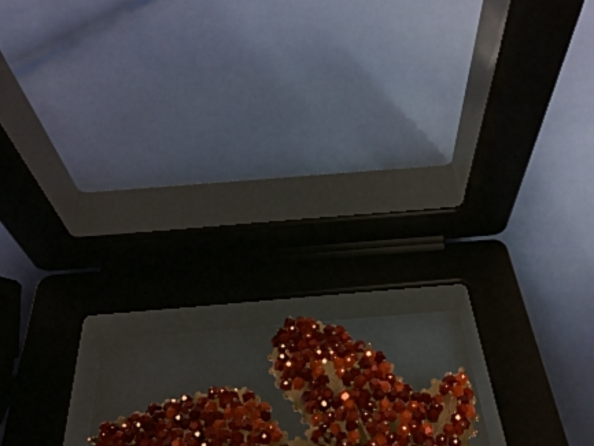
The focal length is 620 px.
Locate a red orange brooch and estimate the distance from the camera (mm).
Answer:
(349, 406), 73 mm

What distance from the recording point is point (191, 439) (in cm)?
7.3

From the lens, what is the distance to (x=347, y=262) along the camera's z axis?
0.092m

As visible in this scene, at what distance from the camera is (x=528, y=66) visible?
6.7cm

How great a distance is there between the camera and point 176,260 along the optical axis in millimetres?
93

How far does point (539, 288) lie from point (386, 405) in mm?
40

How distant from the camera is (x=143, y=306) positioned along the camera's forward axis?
0.090 meters

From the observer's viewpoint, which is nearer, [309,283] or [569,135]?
[309,283]

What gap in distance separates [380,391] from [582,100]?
0.074 m

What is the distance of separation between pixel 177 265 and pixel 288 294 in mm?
17

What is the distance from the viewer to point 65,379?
0.276 ft

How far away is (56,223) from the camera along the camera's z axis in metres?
0.086

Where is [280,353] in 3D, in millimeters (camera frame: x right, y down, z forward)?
(-2, 17, 79)

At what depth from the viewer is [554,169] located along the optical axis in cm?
10.8

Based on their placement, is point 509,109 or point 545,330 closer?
point 509,109

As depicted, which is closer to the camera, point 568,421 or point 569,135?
point 568,421

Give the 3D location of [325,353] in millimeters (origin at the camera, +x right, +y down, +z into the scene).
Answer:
(4, 17, 78)

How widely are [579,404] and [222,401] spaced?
5.1 cm
